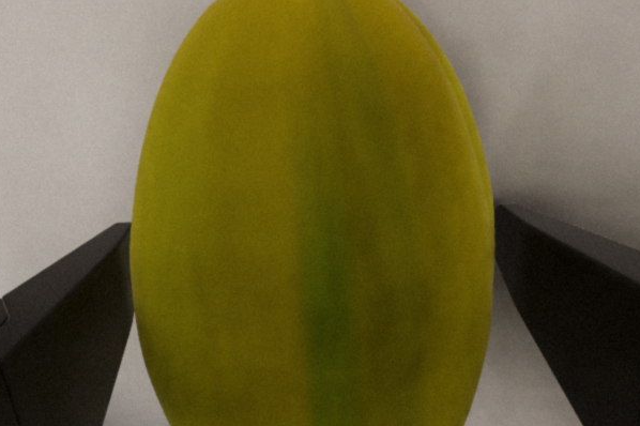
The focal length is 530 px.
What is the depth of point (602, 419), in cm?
8.3
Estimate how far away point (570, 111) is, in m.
0.106
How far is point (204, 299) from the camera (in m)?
0.073
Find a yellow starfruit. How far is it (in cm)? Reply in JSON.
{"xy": [333, 104], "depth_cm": 7.1}
